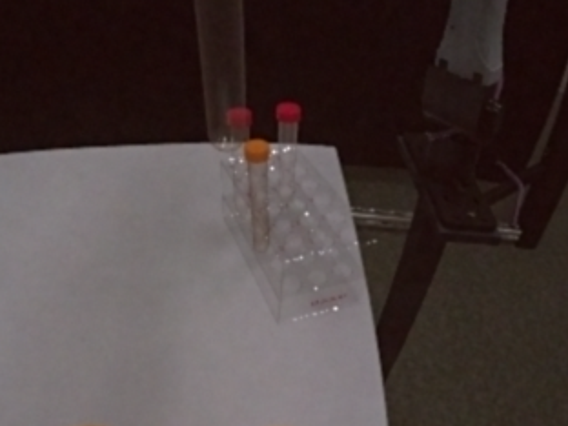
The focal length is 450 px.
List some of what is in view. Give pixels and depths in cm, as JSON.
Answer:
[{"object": "clear plastic tube rack", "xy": [314, 268], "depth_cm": 33.0}]

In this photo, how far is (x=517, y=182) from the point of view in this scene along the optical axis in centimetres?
54.4

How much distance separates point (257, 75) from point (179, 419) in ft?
3.88

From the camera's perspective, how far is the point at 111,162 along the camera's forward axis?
552mm

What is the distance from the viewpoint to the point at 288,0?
3.901 ft

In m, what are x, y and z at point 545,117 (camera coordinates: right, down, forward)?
(0.901, -0.351, 1.352)

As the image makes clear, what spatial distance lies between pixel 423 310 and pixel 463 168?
30.20 inches

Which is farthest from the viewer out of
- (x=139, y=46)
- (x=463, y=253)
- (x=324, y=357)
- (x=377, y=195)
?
(x=377, y=195)

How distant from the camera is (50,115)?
4.595 ft

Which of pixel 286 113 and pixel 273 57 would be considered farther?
pixel 273 57

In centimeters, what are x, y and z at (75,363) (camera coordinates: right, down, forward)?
(-16.4, 11.8, 31.3)

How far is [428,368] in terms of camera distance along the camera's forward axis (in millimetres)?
1030

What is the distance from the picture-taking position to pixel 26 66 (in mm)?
1267

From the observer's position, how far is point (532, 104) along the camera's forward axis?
4.365 feet

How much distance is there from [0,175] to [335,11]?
3.281 feet

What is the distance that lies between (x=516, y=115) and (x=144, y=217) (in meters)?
1.35

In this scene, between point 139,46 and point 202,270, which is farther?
point 139,46

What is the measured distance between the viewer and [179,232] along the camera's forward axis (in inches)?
17.56
